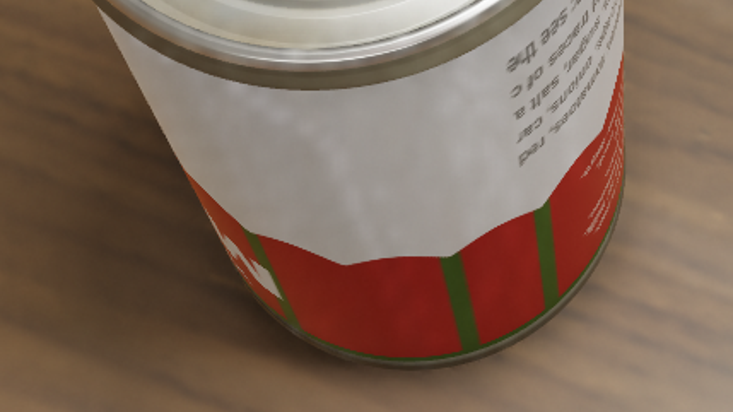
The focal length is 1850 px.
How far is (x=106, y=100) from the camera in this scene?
307 millimetres

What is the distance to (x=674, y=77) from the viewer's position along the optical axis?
11.62 inches

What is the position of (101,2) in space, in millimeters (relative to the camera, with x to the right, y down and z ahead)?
(-28, -22, 197)

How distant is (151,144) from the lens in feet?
0.99

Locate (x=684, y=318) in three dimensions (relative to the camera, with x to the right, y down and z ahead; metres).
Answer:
(0.048, 0.017, 0.279)

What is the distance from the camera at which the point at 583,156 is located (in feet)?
0.80

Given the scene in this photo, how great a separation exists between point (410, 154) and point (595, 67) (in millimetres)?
30

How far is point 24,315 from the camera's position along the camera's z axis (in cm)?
29.3

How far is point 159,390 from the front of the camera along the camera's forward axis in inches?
11.25

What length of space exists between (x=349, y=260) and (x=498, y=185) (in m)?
0.03

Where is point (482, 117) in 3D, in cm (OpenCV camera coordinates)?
(1.3, -1.0, 20.9)

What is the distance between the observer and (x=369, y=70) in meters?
0.19

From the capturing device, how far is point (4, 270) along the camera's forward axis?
0.30 meters

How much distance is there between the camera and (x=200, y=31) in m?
0.19
